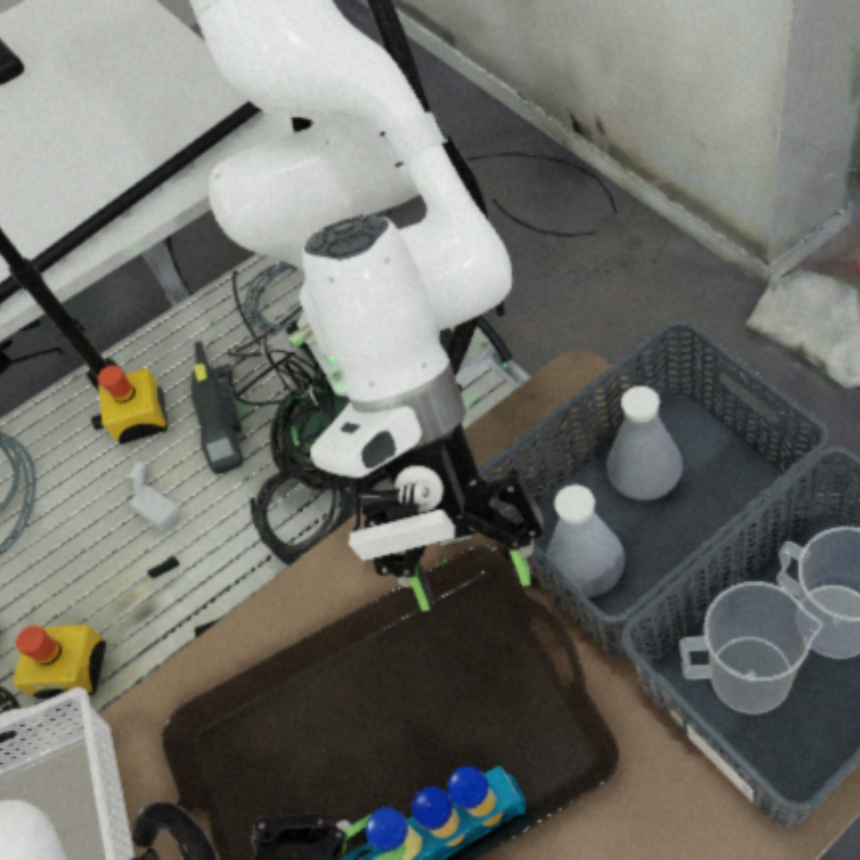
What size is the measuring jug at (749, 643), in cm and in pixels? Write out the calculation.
Real size ≈ 9.4 cm
Opposite edges: (706, 615), (795, 673)
Size in pixels = √((795 - 706)² + (673 - 615)²) = 106 px
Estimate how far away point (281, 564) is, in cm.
133.1
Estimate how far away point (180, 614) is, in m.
1.306
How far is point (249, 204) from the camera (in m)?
1.119
